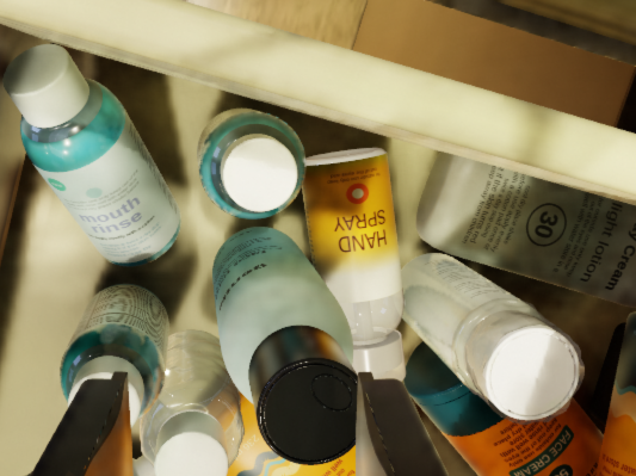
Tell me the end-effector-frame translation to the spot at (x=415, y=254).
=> Right 71mm; down 20mm; forward 214mm.
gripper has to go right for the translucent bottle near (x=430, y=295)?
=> Yes.
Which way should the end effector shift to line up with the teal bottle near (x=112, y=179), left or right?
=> Left.
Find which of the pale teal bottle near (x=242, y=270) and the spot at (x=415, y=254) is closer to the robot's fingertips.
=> The pale teal bottle near (x=242, y=270).
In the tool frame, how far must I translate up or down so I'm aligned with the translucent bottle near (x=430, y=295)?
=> Down 25mm.
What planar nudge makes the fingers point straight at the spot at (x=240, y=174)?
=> Left 2mm; up 26mm.
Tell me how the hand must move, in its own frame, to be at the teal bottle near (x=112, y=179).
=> Left 46mm; up 21mm; forward 148mm.
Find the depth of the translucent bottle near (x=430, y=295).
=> 292mm.
